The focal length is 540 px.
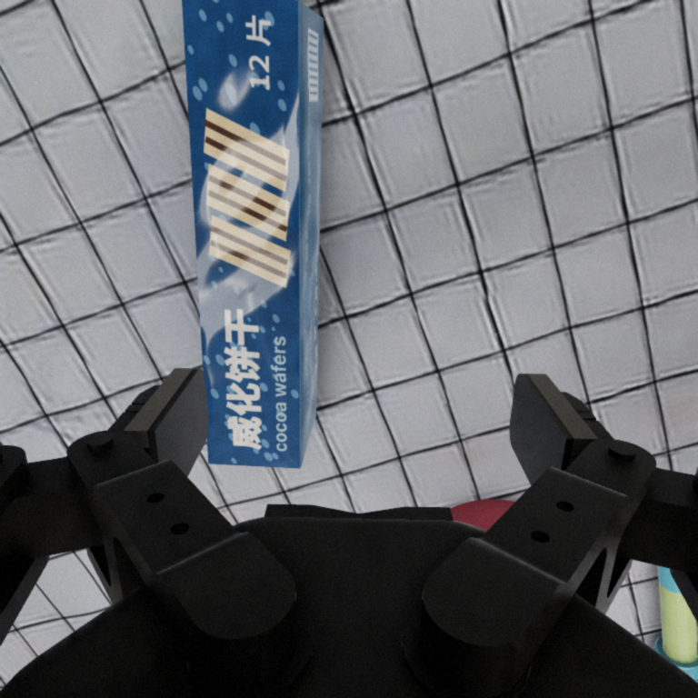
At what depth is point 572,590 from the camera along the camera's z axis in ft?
0.230

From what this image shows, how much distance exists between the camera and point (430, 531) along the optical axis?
8.4cm

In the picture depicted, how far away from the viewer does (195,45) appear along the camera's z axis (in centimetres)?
21.0

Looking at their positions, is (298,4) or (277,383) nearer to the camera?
(298,4)

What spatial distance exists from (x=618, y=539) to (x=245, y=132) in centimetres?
19.8

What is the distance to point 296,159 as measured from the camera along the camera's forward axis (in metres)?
0.224

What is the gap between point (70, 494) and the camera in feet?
0.331

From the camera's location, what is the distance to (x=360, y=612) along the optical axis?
70mm

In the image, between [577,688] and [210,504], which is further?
[210,504]

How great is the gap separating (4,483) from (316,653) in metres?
0.064

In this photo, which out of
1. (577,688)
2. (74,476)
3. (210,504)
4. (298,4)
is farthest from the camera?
(298,4)

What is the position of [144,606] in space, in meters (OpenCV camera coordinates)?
(-0.027, 0.033, 0.070)

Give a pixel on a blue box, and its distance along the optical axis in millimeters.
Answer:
(268, 225), 234 millimeters

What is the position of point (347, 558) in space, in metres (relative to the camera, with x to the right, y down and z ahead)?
(0.000, 0.030, 0.079)

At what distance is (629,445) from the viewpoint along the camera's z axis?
4.09 inches

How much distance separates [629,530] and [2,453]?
118 mm

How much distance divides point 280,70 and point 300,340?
0.114 metres

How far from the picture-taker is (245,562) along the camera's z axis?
2.60 inches
